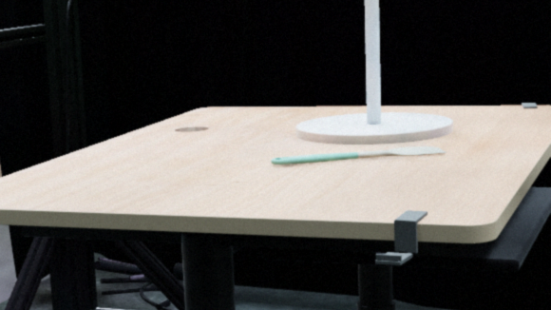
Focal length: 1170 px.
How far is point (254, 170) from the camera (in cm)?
134.2
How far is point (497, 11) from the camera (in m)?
2.622
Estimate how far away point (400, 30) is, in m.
2.683
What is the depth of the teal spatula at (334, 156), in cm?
141.6
